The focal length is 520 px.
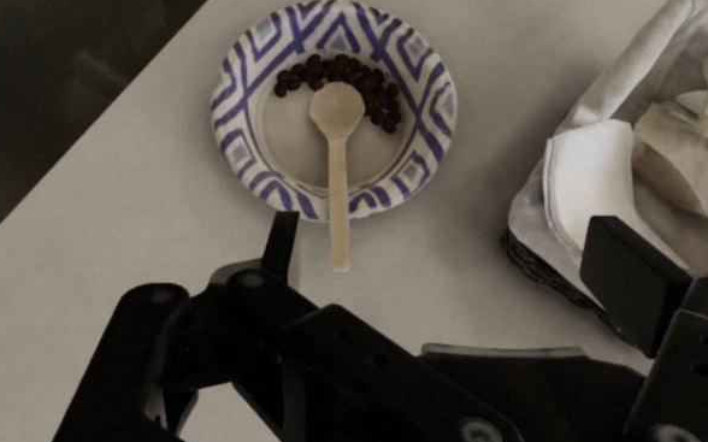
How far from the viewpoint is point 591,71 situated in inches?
14.81

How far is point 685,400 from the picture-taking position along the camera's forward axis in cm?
8.1

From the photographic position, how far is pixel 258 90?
337mm

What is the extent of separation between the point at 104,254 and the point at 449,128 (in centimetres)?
22.8

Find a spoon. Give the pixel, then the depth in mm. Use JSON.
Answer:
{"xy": [337, 129], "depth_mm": 336}

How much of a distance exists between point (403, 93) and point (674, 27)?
15.4 centimetres

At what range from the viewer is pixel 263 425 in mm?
301

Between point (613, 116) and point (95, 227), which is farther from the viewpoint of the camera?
point (613, 116)

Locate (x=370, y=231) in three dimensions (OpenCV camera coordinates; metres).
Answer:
(0.009, 0.005, 0.334)

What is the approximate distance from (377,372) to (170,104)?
1.021 feet

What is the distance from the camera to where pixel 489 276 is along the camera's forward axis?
0.333 m

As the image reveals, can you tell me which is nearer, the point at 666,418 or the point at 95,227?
the point at 666,418

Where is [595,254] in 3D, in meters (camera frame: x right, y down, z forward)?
(0.068, 0.009, 0.155)

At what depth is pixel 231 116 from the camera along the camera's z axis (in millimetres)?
306

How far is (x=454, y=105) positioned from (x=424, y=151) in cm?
3.6

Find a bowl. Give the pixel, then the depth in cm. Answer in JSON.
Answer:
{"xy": [255, 145], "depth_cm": 32.4}

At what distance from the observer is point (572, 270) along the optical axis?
268mm

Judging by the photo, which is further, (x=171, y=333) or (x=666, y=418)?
(x=171, y=333)

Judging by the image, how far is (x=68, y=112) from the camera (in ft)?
3.591
